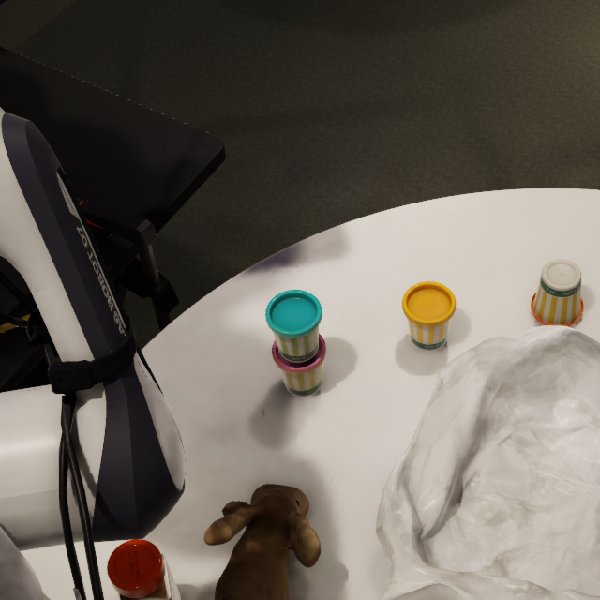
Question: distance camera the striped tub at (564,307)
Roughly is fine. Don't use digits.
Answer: One hundred eleven centimetres

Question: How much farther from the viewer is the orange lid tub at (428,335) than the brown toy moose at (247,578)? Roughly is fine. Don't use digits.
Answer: Eighteen centimetres

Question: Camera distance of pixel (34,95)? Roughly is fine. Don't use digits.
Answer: One hundred thirty-five centimetres

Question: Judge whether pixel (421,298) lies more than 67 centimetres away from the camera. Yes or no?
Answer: Yes

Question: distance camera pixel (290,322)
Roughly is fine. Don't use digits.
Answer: One hundred four centimetres

